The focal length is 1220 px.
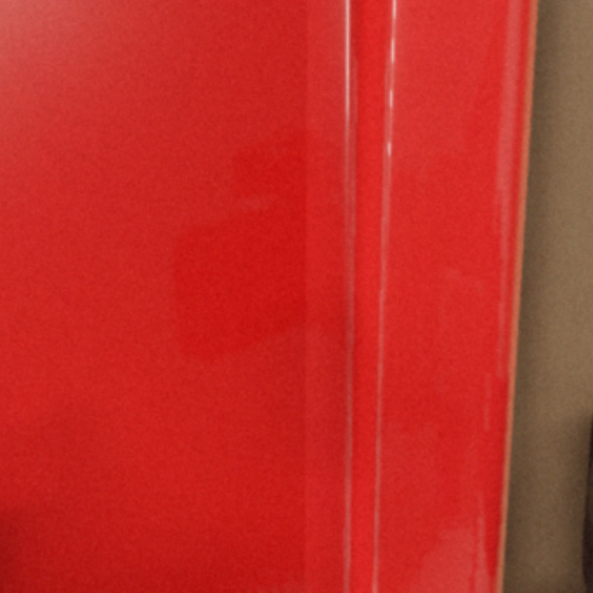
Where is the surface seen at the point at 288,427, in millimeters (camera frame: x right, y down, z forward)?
(-1, 17, 159)

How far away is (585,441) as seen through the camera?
149 mm

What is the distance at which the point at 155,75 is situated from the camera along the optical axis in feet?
0.490

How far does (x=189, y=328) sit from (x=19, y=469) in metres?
0.036

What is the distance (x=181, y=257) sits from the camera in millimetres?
156

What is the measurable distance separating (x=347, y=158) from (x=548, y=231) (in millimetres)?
25

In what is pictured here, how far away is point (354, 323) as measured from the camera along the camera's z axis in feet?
0.491

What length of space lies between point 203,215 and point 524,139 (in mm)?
53

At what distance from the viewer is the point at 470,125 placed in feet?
0.358

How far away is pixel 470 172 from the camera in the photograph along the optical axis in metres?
0.110

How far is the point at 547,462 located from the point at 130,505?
0.058m

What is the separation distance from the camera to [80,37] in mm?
151

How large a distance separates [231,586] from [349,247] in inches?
2.09

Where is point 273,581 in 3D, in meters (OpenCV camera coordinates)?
(-0.003, 0.039, 0.167)

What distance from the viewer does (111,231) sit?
158mm

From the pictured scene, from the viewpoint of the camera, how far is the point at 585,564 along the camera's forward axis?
13.5 cm

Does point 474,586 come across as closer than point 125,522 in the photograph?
Yes

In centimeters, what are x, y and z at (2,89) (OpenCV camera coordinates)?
(-3.8, -2.7, 15.7)

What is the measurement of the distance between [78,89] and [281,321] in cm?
3.9

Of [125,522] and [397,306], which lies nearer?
[397,306]
